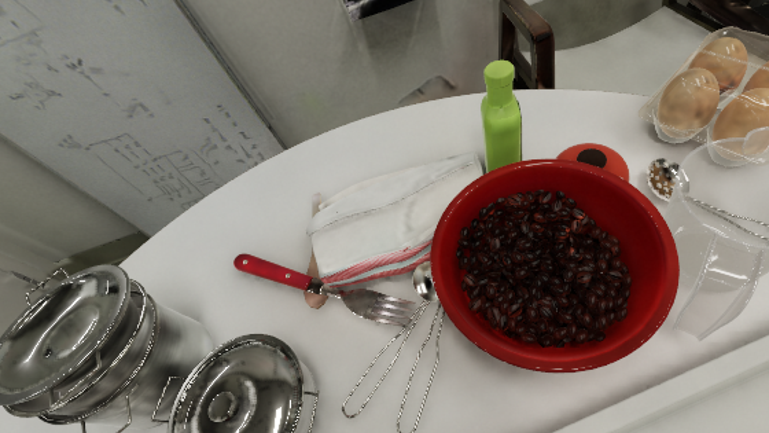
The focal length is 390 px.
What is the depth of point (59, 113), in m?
0.969
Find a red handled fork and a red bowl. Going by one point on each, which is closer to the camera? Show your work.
Red handled fork: at (356, 298), depth ≈ 32.9 cm
Red bowl: at (652, 264), depth ≈ 25.7 cm
Depths: 25.7 < 32.9
Closer to the camera: red bowl
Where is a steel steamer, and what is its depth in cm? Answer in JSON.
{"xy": [131, 318], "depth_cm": 27.4}
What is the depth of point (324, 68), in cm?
109.5
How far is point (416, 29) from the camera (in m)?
1.085
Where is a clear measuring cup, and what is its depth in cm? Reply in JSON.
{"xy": [724, 190], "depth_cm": 28.2}
